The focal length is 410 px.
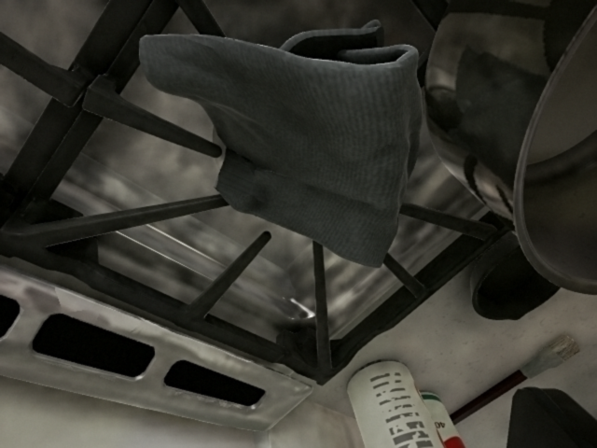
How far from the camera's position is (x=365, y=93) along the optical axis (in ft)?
0.48

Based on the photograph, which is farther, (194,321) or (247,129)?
(194,321)

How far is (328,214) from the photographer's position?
22.1cm

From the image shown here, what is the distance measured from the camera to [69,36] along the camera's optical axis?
24.8 centimetres

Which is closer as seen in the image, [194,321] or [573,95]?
[573,95]

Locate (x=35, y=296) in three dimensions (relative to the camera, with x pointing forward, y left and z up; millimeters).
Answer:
(245, 158, -44)

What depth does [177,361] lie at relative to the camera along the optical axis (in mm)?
297

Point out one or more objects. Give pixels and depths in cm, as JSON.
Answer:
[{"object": "white can", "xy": [399, 413], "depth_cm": 38.7}, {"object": "dark grey towel", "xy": [310, 155], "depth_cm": 18.7}, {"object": "pastry brush", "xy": [569, 346], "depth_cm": 48.0}]

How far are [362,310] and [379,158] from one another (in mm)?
236

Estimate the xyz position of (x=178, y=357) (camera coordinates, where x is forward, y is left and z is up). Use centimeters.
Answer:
(29.3, 8.6, -9.6)

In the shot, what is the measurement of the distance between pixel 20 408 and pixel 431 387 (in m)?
0.41

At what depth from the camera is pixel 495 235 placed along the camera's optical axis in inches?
12.08

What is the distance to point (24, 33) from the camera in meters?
0.24

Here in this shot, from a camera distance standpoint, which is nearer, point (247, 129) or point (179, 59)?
point (179, 59)

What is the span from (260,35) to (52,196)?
174mm

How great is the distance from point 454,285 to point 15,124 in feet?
1.26

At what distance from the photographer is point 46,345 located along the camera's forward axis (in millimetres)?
252

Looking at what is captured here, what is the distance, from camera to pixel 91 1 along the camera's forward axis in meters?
0.24
